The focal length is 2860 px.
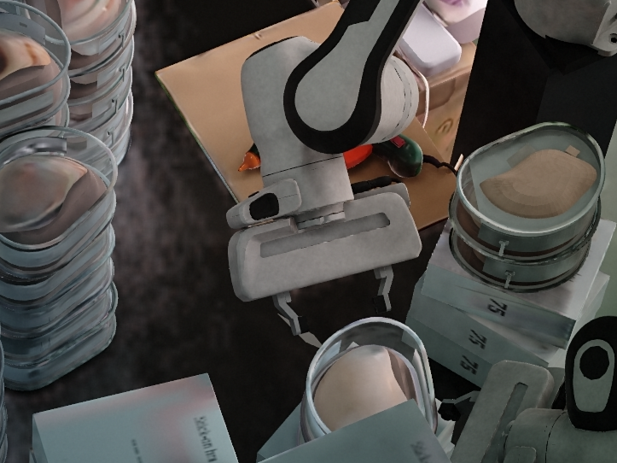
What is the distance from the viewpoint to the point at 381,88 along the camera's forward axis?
112.10 inches

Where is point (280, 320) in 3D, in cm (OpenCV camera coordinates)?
(-3.2, 10.2, 326.3)

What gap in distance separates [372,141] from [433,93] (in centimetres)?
91.4

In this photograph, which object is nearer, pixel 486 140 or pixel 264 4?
pixel 264 4

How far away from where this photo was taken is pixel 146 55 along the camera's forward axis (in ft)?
11.29

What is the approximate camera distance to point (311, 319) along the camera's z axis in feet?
10.72

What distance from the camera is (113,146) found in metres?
3.29

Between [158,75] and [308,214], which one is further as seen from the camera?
[158,75]

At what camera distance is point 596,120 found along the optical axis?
3668mm

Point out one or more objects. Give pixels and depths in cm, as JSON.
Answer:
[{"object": "clear container", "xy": [499, 193], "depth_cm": 299.5}, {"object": "box", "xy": [456, 289], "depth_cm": 310.6}]

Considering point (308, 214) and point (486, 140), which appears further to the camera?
point (486, 140)

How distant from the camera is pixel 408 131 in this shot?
340.6cm

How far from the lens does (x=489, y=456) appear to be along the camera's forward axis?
2.80m

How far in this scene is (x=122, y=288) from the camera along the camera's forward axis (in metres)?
3.27

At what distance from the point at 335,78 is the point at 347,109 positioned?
0.110ft

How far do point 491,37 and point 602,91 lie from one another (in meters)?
0.16

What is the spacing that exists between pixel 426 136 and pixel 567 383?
0.74 metres

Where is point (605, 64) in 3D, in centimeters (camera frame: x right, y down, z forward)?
(36.8, -20.7, 355.1)
